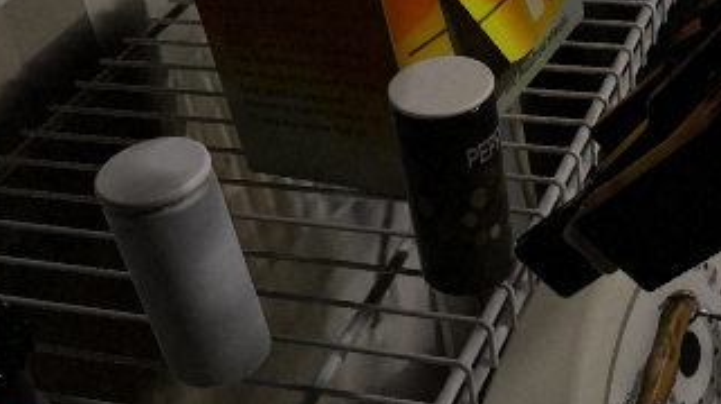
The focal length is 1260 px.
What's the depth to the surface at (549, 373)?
711 mm, roughly.
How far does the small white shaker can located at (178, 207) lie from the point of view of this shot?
Estimated at 458 mm.
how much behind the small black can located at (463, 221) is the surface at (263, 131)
By about 123 mm.
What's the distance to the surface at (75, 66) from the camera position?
788 mm from the camera.
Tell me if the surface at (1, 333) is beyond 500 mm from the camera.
no
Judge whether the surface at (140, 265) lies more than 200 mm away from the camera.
yes
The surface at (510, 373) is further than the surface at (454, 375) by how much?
Close to 238 mm.
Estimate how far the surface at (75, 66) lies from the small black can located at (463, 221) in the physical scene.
Around 369 mm, point to point.
